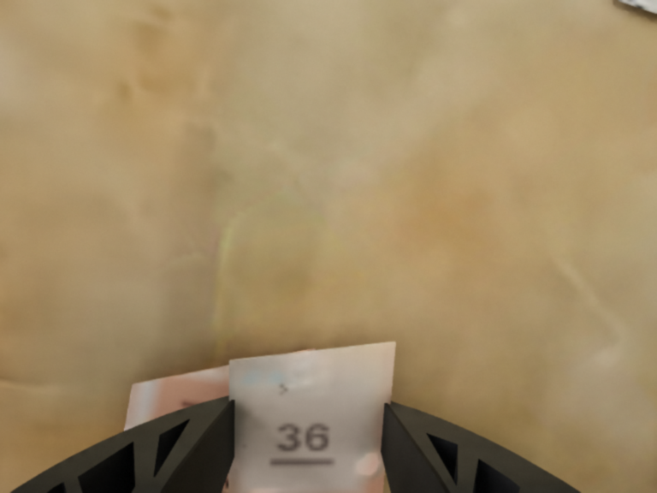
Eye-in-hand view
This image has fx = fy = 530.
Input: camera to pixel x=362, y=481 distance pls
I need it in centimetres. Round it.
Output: 11 centimeters
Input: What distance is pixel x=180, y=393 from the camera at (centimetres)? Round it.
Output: 13 centimeters
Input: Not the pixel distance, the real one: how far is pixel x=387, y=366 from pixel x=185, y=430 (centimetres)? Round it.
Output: 4 centimeters
